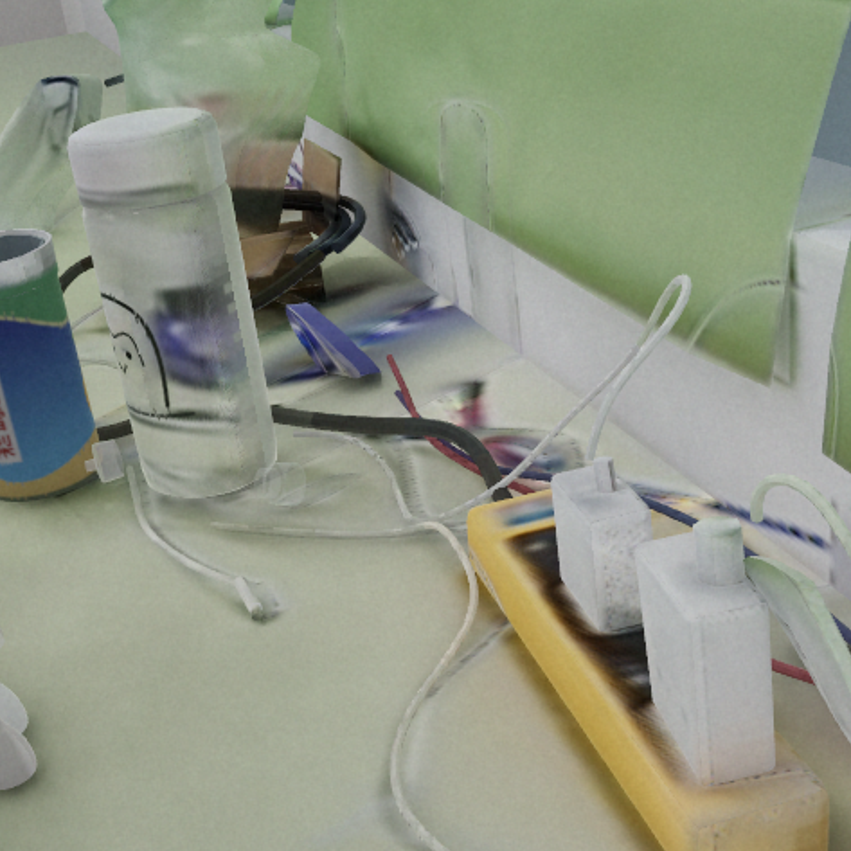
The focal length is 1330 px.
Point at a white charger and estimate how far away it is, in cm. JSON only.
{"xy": [697, 664], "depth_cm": 34.5}
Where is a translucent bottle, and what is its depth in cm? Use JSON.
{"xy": [171, 371], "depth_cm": 60.0}
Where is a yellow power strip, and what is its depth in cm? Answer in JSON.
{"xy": [751, 841], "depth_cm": 35.6}
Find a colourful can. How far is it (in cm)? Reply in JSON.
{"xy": [8, 412], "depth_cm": 63.3}
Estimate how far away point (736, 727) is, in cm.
35.6
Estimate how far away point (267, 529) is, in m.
0.587
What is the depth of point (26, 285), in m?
0.614
